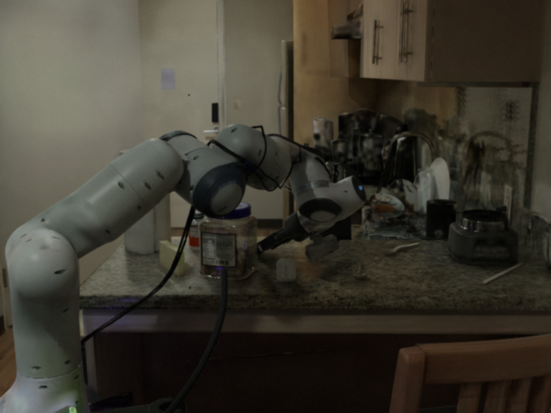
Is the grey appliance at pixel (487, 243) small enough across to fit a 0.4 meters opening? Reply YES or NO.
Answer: YES.
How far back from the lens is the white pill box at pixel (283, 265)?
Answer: ~1.49 meters.
